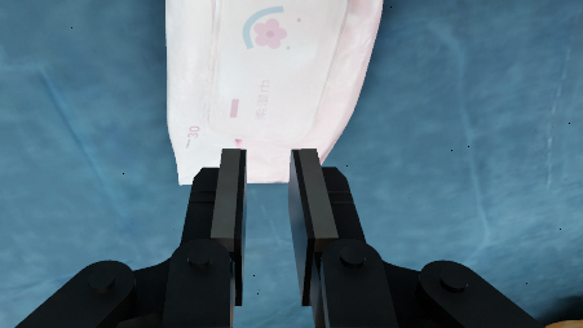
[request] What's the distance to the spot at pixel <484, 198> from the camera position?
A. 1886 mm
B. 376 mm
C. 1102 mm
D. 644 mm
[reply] B
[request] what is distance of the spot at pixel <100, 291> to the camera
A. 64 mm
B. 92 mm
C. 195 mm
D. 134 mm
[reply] B
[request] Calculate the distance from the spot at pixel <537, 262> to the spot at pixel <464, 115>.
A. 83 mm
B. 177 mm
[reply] B
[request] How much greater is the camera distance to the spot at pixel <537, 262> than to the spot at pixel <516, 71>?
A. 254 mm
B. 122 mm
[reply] B
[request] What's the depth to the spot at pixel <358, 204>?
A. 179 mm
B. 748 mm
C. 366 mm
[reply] C
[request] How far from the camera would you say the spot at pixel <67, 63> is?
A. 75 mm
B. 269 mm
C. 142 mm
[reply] B
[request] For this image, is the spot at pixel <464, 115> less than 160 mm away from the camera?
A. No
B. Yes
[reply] A
